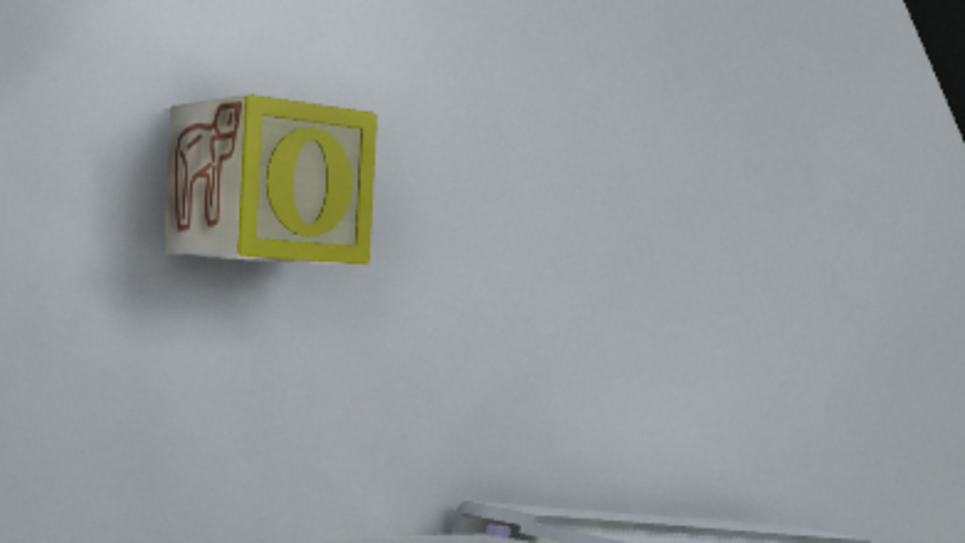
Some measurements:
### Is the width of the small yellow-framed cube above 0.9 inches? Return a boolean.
true

